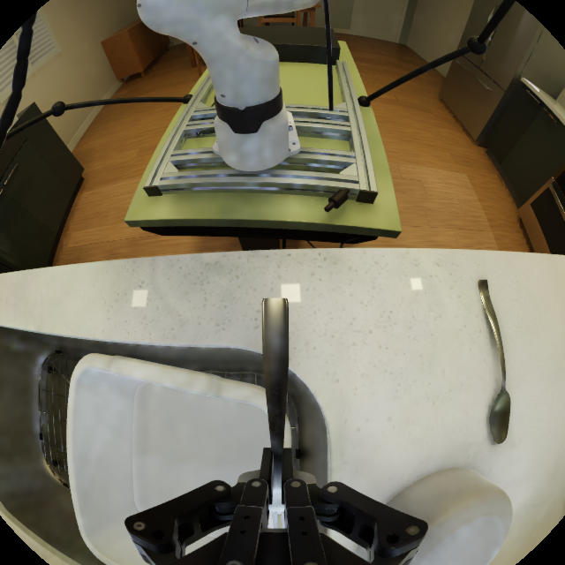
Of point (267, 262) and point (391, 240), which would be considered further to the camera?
point (391, 240)

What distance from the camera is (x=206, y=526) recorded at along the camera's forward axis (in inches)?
3.21

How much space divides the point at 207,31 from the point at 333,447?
0.479m

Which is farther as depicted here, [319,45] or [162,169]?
[319,45]

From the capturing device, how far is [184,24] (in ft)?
0.558

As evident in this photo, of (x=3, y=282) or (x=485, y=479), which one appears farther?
(x=3, y=282)

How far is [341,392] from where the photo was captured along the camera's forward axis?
0.213m

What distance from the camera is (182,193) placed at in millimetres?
501

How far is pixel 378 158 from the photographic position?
0.532m

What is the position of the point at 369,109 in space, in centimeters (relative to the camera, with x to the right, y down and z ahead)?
(26.2, -52.0, 60.6)

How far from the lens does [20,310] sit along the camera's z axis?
0.791ft

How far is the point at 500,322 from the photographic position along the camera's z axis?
8.99 inches

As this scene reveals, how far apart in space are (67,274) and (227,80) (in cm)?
35.6

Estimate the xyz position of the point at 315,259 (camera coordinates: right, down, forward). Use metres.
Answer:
(0.034, -0.023, 0.258)

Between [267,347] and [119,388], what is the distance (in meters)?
0.348

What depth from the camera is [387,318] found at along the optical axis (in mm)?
236

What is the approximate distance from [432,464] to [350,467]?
0.092m
